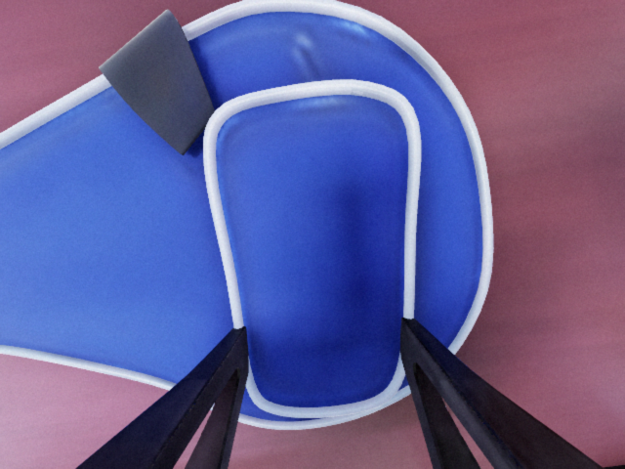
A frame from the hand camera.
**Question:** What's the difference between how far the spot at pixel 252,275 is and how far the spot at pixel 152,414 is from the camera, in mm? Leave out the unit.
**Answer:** 33

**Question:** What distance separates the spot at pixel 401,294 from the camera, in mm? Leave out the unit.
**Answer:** 88

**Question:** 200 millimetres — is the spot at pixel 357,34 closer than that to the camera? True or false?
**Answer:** True

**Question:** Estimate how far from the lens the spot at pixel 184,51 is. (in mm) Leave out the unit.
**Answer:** 71

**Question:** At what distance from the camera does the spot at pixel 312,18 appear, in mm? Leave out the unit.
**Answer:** 76

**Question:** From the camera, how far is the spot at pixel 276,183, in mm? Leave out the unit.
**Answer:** 76

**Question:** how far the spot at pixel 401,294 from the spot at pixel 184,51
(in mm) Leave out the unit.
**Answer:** 123

